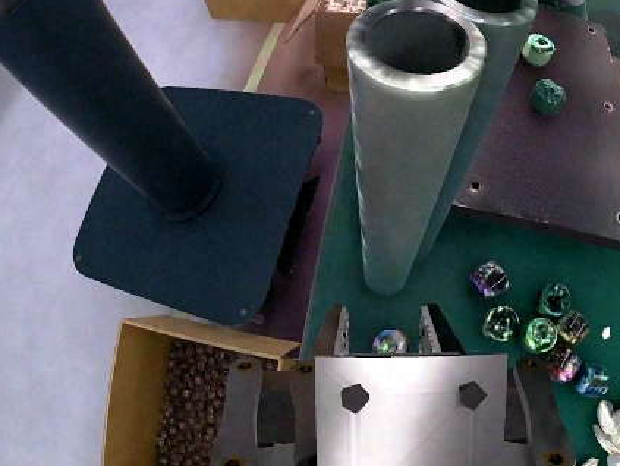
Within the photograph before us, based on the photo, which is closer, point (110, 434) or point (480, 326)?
point (480, 326)

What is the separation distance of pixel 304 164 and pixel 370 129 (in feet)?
2.457

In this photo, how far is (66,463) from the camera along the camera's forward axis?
913 mm

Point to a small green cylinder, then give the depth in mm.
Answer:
(548, 90), 184 mm

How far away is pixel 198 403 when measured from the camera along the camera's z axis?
78.0 cm

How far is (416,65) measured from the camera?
0.075m

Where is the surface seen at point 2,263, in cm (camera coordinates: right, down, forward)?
(-121.8, 8.3, 119.8)

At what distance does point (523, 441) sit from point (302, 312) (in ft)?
2.854

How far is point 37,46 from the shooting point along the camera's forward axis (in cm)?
34.4

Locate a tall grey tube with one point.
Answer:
(400, 125)

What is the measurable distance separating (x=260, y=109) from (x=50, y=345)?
3.238 feet

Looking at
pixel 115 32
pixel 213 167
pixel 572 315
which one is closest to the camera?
pixel 572 315

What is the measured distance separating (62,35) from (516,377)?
52.4 cm

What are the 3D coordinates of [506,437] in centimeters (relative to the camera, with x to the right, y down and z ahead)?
(6.5, 6.9, 10.6)

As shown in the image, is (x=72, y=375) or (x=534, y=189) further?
(x=72, y=375)

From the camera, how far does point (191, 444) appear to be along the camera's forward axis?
2.469 ft

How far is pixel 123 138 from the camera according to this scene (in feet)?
1.790

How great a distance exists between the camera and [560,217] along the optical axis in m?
0.173

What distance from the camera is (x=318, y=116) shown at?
848 mm
